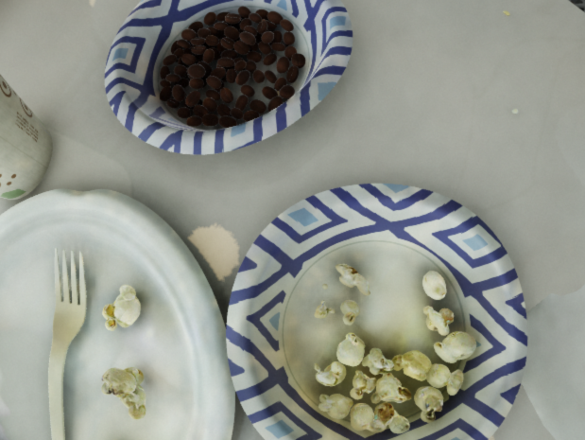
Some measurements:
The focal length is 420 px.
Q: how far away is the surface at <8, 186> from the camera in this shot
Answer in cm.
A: Approx. 22.6 cm.
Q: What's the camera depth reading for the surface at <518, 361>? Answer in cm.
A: Approx. 17.2 cm.
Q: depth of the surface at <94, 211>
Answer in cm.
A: Approx. 22.3 cm.
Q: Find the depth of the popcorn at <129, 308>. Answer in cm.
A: Approx. 21.4 cm.
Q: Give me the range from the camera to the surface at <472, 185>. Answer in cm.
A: Approx. 23.1 cm.
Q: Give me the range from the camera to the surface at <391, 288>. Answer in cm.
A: Approx. 21.9 cm.
